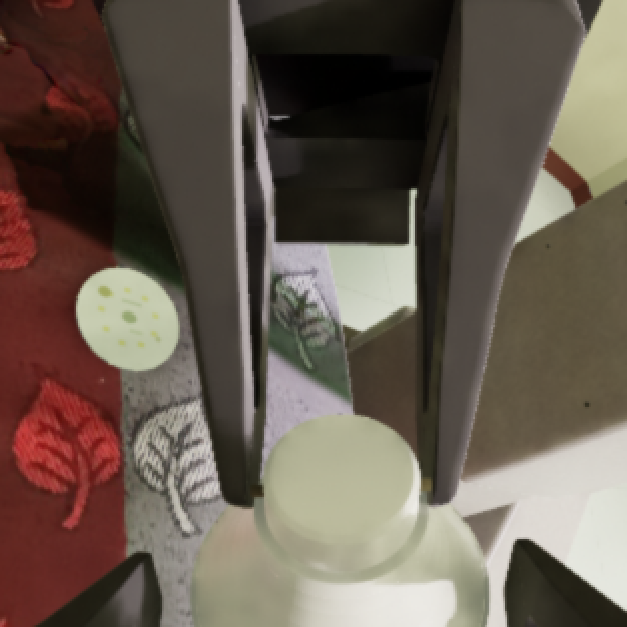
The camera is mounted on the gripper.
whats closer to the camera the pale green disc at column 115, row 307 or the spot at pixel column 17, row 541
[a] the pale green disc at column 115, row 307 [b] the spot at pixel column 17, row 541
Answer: [b] the spot at pixel column 17, row 541
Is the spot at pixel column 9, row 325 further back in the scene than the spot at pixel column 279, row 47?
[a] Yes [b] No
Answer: [a] Yes
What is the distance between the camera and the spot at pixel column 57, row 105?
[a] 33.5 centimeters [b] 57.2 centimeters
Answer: [a] 33.5 centimeters
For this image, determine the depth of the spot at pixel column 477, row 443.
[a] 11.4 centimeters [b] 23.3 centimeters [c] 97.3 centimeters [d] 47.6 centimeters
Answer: [d] 47.6 centimeters
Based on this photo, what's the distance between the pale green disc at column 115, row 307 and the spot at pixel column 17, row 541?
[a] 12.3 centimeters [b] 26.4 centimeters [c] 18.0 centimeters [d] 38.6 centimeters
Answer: [a] 12.3 centimeters
